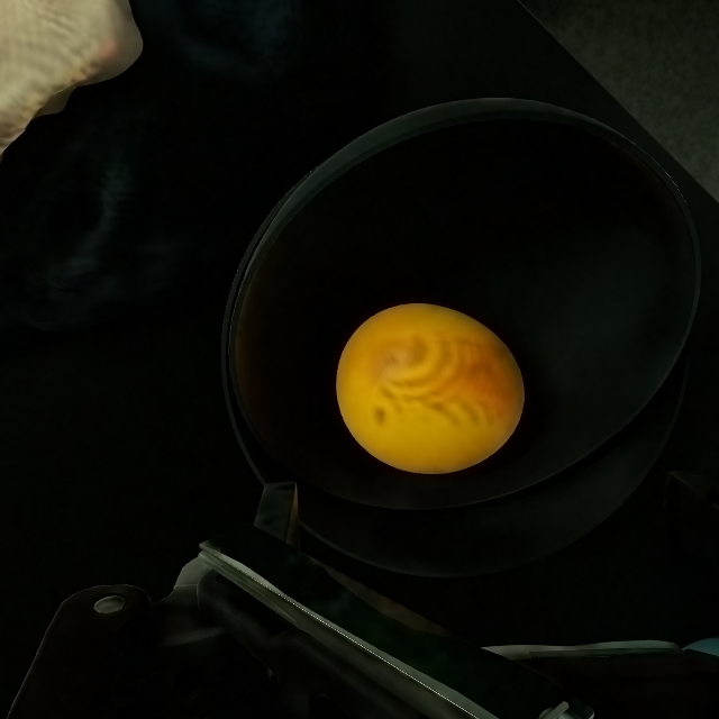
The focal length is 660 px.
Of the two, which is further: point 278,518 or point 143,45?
point 143,45

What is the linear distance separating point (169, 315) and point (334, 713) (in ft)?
0.749

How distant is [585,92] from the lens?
0.907 feet

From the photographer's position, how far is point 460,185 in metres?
0.237

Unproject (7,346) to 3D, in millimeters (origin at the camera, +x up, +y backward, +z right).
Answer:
(6, -292, -156)

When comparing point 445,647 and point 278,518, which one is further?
point 278,518

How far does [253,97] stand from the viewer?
0.745 ft

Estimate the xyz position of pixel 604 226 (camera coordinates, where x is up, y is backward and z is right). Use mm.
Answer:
(48, -237, 88)

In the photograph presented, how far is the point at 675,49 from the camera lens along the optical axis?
95.9 cm

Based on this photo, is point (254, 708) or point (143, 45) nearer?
point (254, 708)

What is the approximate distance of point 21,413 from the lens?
0.299m

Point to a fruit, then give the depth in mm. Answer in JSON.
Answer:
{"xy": [430, 388], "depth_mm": 229}

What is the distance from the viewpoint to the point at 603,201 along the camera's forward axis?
0.752 ft

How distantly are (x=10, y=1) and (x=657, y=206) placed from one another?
197 millimetres

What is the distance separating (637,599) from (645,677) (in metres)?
0.276

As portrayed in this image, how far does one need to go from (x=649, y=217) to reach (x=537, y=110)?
6.9 cm

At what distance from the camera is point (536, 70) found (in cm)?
27.4

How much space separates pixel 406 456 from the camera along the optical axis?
0.799 feet
